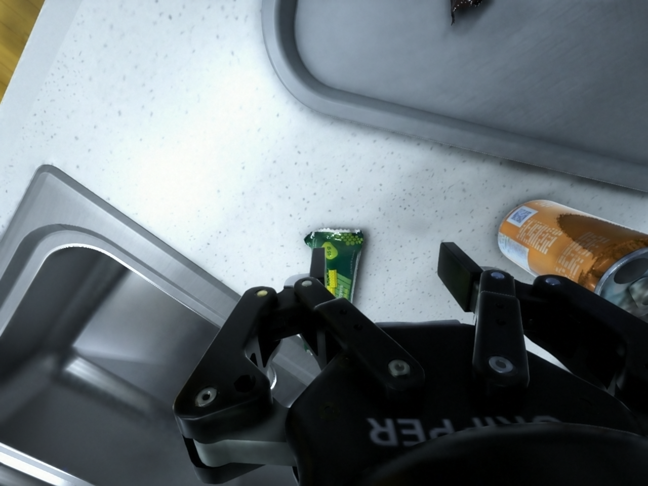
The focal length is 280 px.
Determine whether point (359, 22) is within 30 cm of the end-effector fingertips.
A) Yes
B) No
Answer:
A
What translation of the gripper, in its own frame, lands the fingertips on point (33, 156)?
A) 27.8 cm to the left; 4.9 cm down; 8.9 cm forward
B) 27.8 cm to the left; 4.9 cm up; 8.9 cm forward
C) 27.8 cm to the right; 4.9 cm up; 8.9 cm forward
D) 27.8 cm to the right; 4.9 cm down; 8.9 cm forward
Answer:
B
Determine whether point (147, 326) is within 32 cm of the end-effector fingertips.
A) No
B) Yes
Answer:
A
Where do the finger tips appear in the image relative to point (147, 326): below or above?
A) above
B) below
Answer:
A
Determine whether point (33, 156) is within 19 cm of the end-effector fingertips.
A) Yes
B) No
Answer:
B
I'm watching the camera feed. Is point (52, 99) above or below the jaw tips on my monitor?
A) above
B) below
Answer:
A
